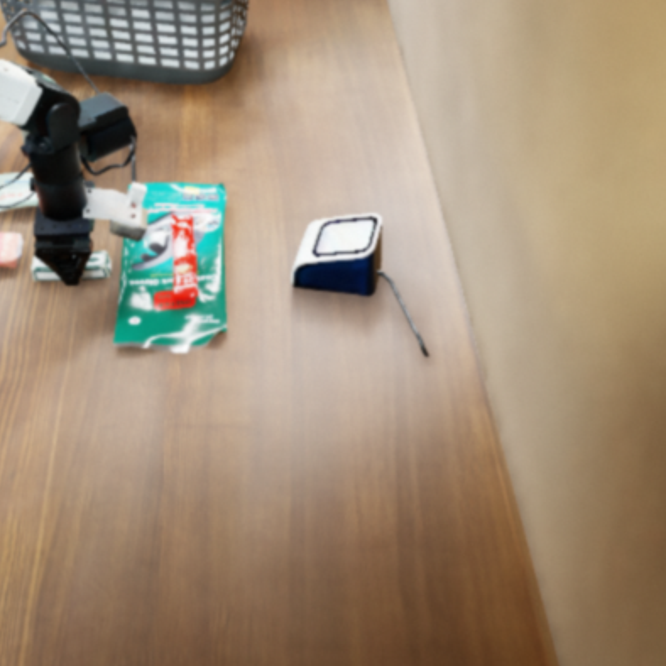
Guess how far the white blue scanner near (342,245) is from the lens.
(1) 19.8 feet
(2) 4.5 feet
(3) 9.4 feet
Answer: 2
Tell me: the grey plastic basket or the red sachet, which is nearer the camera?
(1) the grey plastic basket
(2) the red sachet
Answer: 2
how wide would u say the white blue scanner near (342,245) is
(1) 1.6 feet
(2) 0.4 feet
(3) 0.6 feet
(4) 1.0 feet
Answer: 2
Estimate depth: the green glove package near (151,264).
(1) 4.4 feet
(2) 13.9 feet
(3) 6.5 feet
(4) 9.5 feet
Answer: 1
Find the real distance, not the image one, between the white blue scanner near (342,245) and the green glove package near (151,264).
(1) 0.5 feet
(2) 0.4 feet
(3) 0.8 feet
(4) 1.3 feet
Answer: 3
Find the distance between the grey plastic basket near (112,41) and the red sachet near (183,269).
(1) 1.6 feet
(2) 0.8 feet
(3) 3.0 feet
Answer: 1
